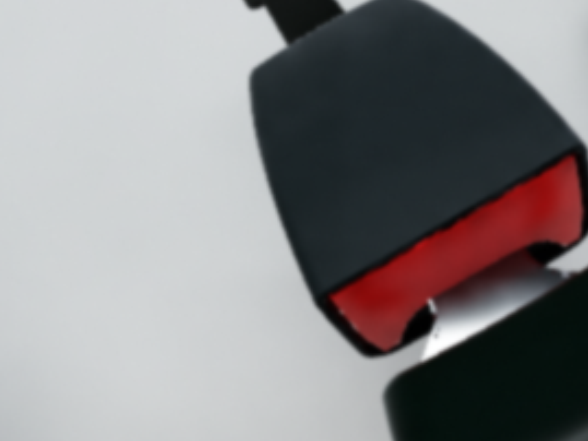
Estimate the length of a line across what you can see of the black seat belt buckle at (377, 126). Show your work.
Physical span ≈ 4.6 cm
Endpoints: (271, 189), (500, 55)
Apparent span = √((500 - 271)² + (189 - 55)²) = 265 px
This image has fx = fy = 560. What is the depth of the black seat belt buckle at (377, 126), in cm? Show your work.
Distance from the camera = focal length · physical span / apparent span = 560 · 4.6 / 265 = 9.7 cm
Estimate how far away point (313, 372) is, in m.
0.163
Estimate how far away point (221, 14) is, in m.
0.296
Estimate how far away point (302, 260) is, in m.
0.084
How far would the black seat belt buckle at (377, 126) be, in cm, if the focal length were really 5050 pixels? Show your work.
Distance from the camera = focal length · physical span / apparent span = 5050 · 4.6 / 265 = 87.7 cm
